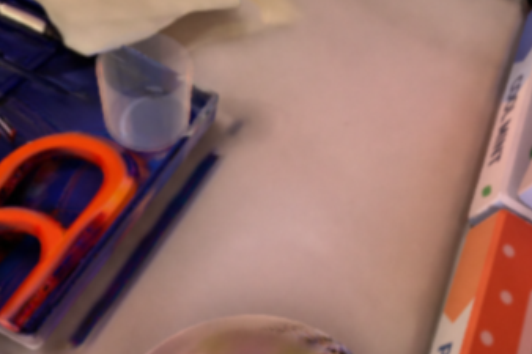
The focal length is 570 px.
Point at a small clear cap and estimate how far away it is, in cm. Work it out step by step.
Location: (150, 121)
Endpoints: (144, 31), (144, 151)
Size in the image = 151 − 31 = 120 px
Real size ≈ 2.7 cm
Distance from the camera = focal length × real size ÷ size in the image = 570 × 2.7 ÷ 120 = 12.8 cm
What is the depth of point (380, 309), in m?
0.130
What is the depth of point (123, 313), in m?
0.117
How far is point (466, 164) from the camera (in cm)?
15.8
